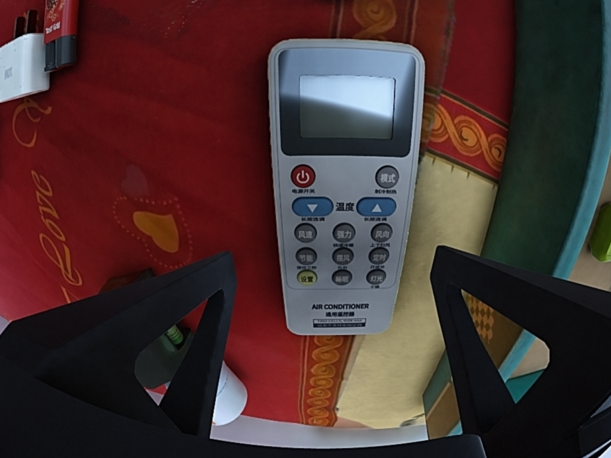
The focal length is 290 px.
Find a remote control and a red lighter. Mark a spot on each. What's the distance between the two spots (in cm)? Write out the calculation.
Remote control: at (341, 192), depth ≈ 10.4 cm
Red lighter: at (62, 46), depth ≈ 7.0 cm
Difference across the image ≈ 14.2 cm
Depth difference = 10.4 - 7.0 = 3.4 cm
Distance = sqrt(difference across the image^2 + depth difference^2) = sqrt(14.2^2 + 3.4^2) = 14.6 cm
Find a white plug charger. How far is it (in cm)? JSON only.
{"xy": [36, 83], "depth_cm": 7.5}
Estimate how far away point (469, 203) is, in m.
0.124
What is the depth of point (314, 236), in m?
0.112
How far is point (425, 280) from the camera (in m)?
0.146
